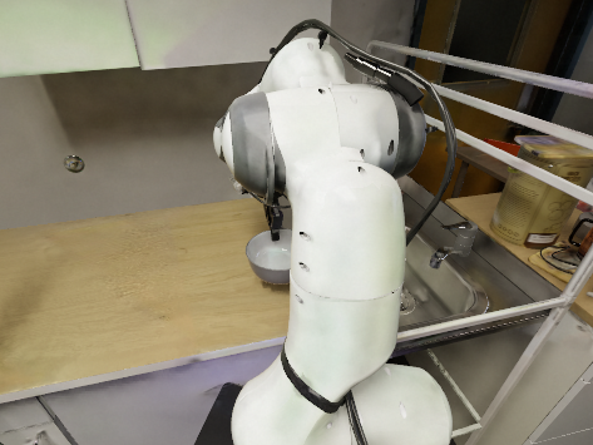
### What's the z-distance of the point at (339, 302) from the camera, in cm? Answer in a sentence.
The point at (339, 302) is at a depth of 28.8cm.

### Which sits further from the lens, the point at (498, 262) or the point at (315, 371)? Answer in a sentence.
Between the point at (315, 371) and the point at (498, 262), the one lying at greater depth is the point at (498, 262).

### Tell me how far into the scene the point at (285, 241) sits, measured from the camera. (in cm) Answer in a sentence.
The point at (285, 241) appears at a camera distance of 92.5cm.

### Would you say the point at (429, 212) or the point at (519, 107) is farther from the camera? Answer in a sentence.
Depth comparison of the point at (429, 212) and the point at (519, 107): the farther is the point at (519, 107).

